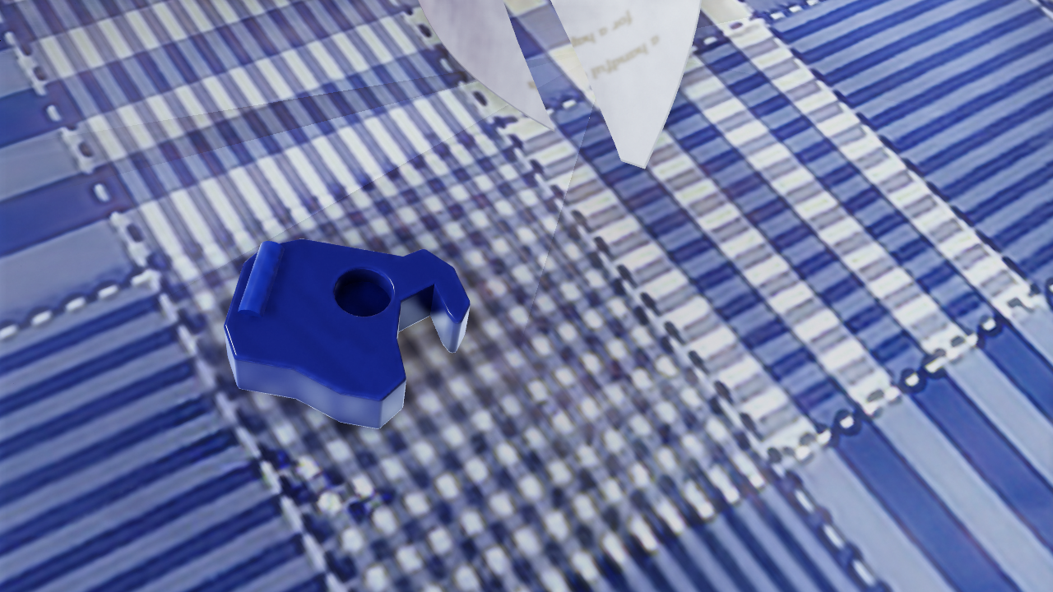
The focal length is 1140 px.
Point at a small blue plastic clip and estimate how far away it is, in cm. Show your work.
Position in the image: (313, 325)
Opposite edges: (328, 415), (359, 248)
Size in pixels = sqrt((359 - 328)^2 + (415 - 248)^2) = 170 px
Physical size ≈ 2.6 cm
Distance from the camera = focal length * physical size / size in pixels = 1140 * 2.6 / 170 = 17.4 cm
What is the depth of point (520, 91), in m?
0.206
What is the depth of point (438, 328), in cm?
17.3
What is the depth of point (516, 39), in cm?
21.4
